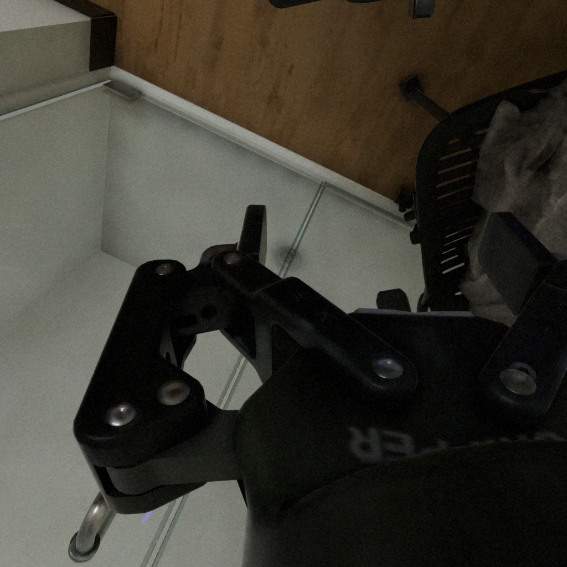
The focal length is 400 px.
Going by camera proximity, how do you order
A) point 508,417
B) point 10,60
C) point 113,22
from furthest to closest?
point 113,22
point 10,60
point 508,417

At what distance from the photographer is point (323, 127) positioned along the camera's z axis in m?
1.226

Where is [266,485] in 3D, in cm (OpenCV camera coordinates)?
(-0.3, 3.3, 6.5)

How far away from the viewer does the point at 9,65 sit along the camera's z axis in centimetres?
92.6

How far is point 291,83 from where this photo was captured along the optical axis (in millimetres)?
1176

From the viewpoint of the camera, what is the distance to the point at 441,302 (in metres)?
0.901

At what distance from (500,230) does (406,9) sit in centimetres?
111.3

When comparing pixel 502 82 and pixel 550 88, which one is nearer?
pixel 550 88

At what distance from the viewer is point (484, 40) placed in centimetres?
99.9

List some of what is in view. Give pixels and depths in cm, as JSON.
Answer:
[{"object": "black office chair", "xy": [436, 294], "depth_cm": 88.6}]

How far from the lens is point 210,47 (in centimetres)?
117.5

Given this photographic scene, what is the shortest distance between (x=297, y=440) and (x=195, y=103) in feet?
4.558

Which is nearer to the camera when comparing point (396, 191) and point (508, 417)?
point (508, 417)

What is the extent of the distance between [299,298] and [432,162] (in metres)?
0.729

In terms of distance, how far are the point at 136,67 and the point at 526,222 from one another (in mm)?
1212

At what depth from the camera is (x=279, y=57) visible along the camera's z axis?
1.143 meters

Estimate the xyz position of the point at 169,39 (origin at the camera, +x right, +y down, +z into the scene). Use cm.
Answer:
(-34.0, -72.8, 119.1)

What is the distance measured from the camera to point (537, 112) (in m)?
0.631
